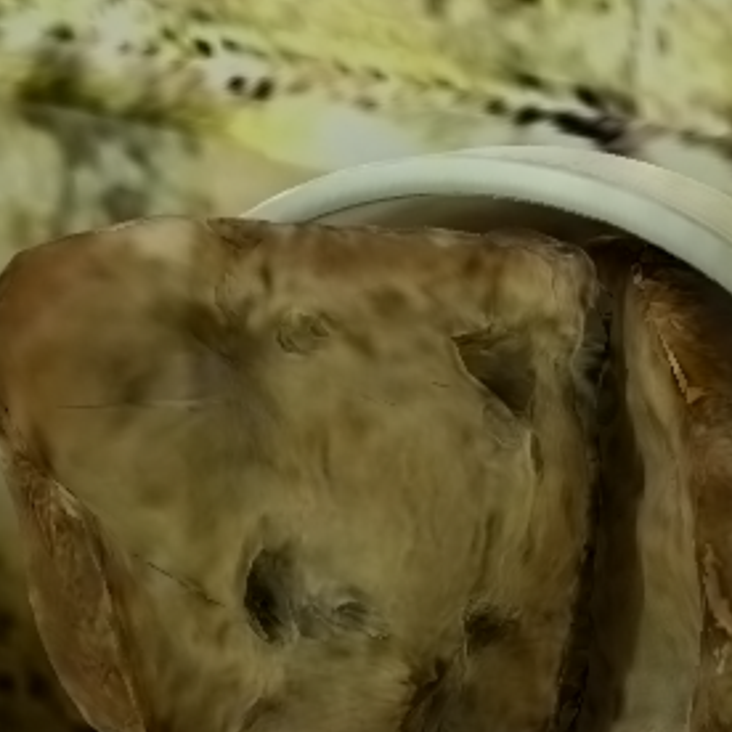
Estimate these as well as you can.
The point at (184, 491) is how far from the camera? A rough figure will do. 19 cm or so.
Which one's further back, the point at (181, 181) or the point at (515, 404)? The point at (181, 181), it's more distant.
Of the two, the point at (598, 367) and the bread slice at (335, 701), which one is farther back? My answer is the point at (598, 367).
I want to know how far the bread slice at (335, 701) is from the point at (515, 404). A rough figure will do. Around 4 cm, point to point.
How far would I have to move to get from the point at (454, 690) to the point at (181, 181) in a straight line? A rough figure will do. I'd say 11 cm.
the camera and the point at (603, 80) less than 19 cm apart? Nope.
